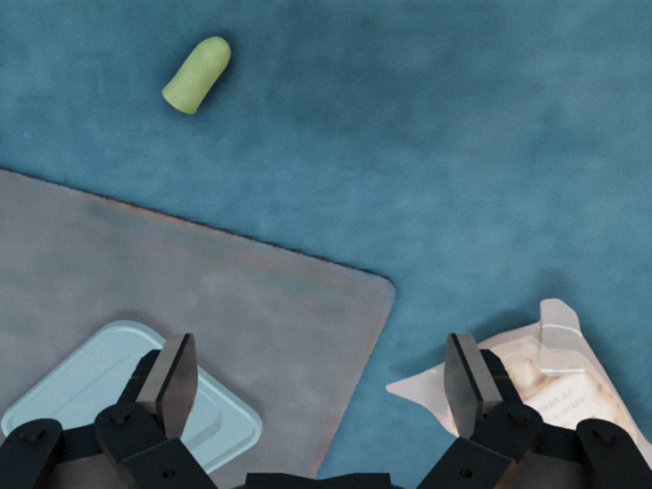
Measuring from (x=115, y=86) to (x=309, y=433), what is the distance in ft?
0.757

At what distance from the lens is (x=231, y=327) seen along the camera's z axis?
319 millimetres

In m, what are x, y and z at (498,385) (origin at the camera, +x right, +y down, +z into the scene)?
(0.048, 0.039, 0.158)

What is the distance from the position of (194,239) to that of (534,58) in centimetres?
18.0

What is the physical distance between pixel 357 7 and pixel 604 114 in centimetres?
11.7

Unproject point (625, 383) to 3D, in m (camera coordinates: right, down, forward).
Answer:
(0.171, 0.079, 0.326)

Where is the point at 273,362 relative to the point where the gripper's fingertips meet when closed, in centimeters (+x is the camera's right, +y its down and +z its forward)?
(-2.9, 3.3, 14.2)

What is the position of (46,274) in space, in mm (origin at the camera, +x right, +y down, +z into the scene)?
(-151, 16, 308)

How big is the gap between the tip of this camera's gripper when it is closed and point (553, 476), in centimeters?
7.9

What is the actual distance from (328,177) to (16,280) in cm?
18.1

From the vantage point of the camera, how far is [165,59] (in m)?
0.249

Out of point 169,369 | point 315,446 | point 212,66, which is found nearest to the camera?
point 169,369

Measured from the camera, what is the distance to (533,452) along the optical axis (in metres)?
0.134

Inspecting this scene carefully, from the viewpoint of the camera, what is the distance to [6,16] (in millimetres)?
244

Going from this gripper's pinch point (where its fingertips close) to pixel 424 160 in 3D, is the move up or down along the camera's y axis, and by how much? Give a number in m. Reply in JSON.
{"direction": "up", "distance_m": 0.074}

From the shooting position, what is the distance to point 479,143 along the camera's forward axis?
260 mm

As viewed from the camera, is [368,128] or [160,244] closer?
[368,128]

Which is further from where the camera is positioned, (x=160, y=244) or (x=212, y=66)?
(x=160, y=244)

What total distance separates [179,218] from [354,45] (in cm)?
12.0

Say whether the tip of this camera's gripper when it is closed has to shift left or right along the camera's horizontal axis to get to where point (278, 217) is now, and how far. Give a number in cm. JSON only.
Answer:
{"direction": "left", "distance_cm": 2.2}

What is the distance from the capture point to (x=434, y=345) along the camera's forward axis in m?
0.320

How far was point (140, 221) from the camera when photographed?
0.944 ft

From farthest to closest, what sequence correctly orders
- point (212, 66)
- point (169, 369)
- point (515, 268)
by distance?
1. point (515, 268)
2. point (212, 66)
3. point (169, 369)

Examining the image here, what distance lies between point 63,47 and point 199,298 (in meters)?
0.138

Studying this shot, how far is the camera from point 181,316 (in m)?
0.317

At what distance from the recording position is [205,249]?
0.294m
